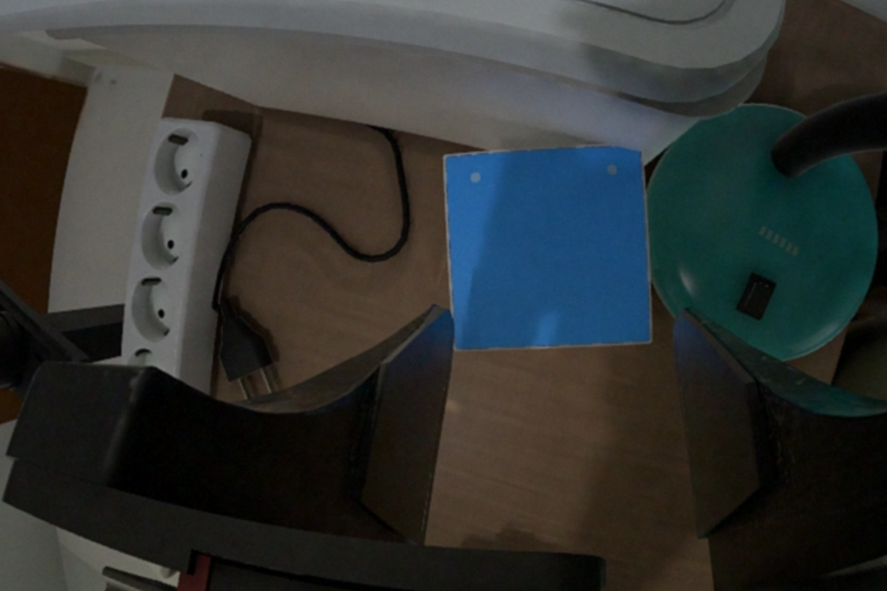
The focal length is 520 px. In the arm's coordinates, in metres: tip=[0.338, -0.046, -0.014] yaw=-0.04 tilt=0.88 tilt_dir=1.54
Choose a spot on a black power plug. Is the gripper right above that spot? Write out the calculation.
Black power plug: pixel (250, 358)
Where the gripper would land: (561, 297)
Gap right in the image ≈ -0.177 m
Gap up in the image ≈ -0.040 m
Image right, in the arm's axes = (cos(yaw), sin(yaw)) = (cos(-0.04), sin(-0.04)) = (0.999, -0.040)
Image up, in the arm's axes = (-sin(yaw), cos(yaw)) = (0.040, 0.999)
Move = gap right × image right + gap up × image up = -0.177 × (0.999, -0.040) + (-0.040) × (0.040, 0.999) = (-0.178, -0.033) m
Goal = tip + move = (0.338, -0.046) + (-0.178, -0.033) = (0.160, -0.079) m
Length of the move = √((-0.178)² + (-0.033)²) = 0.181 m
Lined up (within 0.02 m)? 0.181 ≥ 0.02, so no
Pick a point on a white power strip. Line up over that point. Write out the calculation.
White power strip: pixel (187, 197)
Where the gripper would land: (561, 297)
Gap right in the image ≈ -0.203 m
Gap up in the image ≈ 0.053 m
Image right, in the arm's axes = (cos(yaw), sin(yaw)) = (cos(-0.04), sin(-0.04)) = (0.999, -0.040)
Image up, in the arm's axes = (-sin(yaw), cos(yaw)) = (0.040, 0.999)
Move = gap right × image right + gap up × image up = -0.203 × (0.999, -0.040) + 0.053 × (0.040, 0.999) = (-0.201, 0.061) m
Goal = tip + move = (0.338, -0.046) + (-0.201, 0.061) = (0.137, 0.015) m
Length of the move = √((-0.201)² + 0.061²) = 0.210 m
Lined up before the move (within 0.02 m)? 0.210 ≥ 0.02, so no
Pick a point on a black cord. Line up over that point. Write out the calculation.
Black cord: pixel (386, 135)
Where the gripper would land: (561, 297)
Gap right in the image ≈ -0.093 m
Gap up in the image ≈ 0.081 m
Image right, in the arm's axes = (cos(yaw), sin(yaw)) = (cos(-0.04), sin(-0.04)) = (0.999, -0.040)
Image up, in the arm's axes = (-sin(yaw), cos(yaw)) = (0.040, 0.999)
Move = gap right × image right + gap up × image up = -0.093 × (0.999, -0.040) + 0.081 × (0.040, 0.999) = (-0.090, 0.085) m
Goal = tip + move = (0.338, -0.046) + (-0.090, 0.085) = (0.248, 0.039) m
Length of the move = √((-0.090)² + 0.085²) = 0.124 m
Lined up before the move (within 0.02 m)? 0.124 ≥ 0.02, so no
